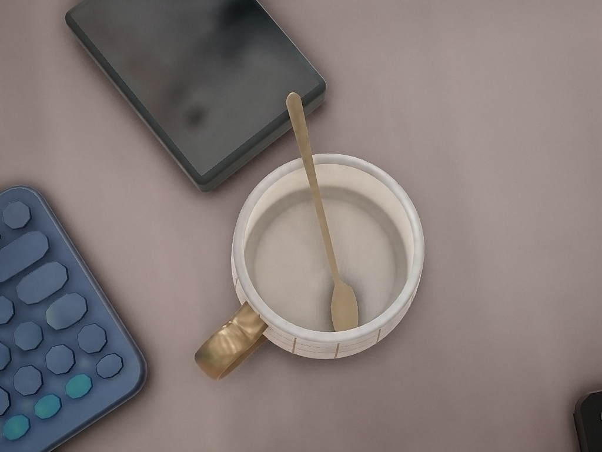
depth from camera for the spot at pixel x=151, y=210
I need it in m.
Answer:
0.507 m.
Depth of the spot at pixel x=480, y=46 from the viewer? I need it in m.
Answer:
0.521 m.
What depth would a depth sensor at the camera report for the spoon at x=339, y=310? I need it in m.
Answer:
0.479 m.
